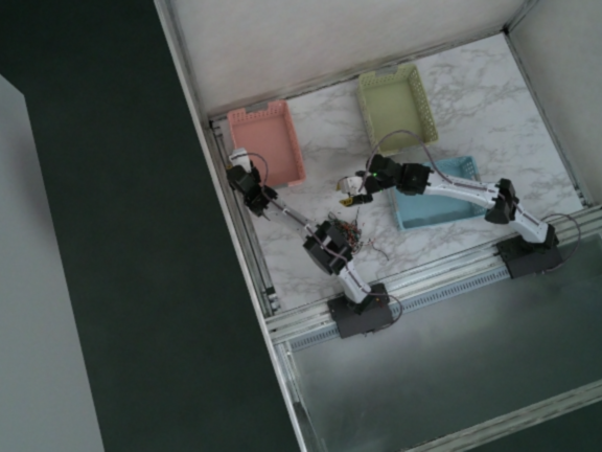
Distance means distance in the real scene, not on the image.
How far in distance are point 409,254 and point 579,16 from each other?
919mm

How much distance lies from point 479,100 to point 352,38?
55.3cm

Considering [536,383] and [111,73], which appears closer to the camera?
[536,383]

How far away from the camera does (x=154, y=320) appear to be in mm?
2171

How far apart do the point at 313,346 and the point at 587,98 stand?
1226 millimetres

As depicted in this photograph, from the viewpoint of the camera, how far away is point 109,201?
2.251 metres

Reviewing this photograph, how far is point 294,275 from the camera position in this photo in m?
1.488

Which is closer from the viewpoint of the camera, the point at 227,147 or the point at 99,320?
the point at 227,147

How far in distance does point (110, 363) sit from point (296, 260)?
125.5 centimetres

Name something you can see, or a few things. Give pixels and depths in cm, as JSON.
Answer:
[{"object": "green basket", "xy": [387, 116], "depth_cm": 161.3}, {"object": "pink basket", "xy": [276, 148], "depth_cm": 155.5}]

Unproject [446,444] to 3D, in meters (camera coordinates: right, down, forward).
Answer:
(0.457, 0.690, 1.442)

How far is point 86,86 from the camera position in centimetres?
234.7

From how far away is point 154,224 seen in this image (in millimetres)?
2253

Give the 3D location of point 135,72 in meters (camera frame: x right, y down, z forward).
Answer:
(-0.927, -0.856, 2.387)

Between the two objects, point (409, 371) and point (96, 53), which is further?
point (96, 53)

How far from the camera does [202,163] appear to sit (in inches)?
91.84

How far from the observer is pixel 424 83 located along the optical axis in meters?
1.652

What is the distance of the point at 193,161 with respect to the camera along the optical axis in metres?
2.330
